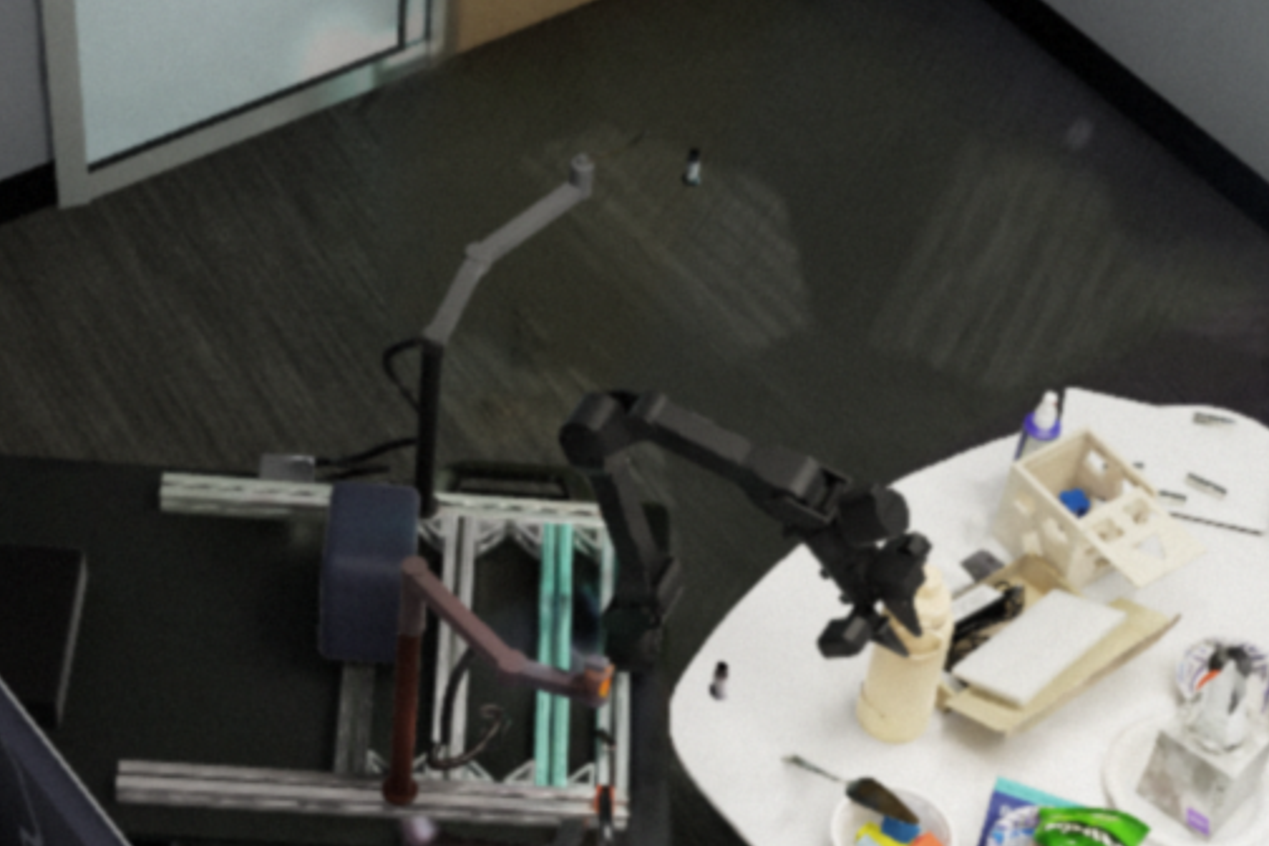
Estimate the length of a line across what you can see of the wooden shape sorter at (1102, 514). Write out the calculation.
Real size ≈ 17.0 cm
Endpoints: (1051, 566), (1143, 474)
Apparent size = √((1143 - 1051)² + (566 - 474)²) = 130 px
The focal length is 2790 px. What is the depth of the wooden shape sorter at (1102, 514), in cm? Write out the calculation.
Depth = focal length · real size / apparent size = 2790 · 17.0 / 130 = 364.8 cm
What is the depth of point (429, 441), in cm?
349.2
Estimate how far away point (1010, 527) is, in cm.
372.6
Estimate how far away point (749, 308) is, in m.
5.13
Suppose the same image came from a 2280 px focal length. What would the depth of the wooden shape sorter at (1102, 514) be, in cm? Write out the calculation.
Depth = focal length · real size / apparent size = 2280 · 17.0 / 130 = 298.2 cm
